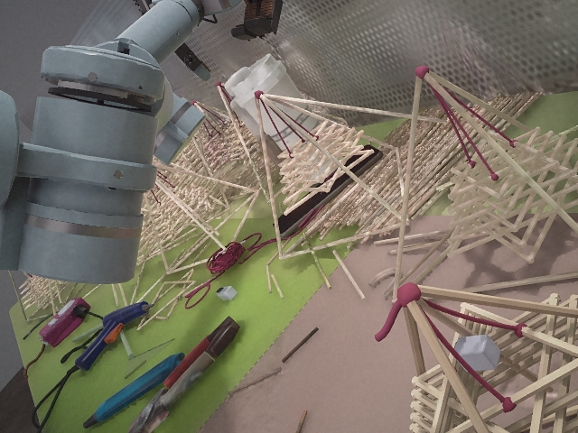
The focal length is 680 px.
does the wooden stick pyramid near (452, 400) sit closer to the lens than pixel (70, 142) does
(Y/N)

Y

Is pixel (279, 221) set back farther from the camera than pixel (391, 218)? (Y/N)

Y

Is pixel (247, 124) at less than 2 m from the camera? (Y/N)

Y

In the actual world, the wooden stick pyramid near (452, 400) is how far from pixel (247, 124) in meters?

0.724

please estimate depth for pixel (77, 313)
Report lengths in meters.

1.234

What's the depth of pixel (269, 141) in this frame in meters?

0.959

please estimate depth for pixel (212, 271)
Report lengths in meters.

0.926

